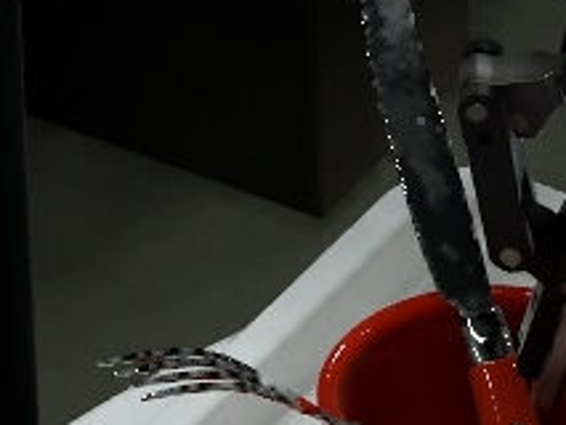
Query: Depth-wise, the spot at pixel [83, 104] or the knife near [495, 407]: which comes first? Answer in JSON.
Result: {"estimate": "knife near [495, 407]"}
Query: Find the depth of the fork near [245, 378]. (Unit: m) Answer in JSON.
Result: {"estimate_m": 1.78}
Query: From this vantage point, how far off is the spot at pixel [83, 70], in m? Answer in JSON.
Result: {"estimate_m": 3.25}
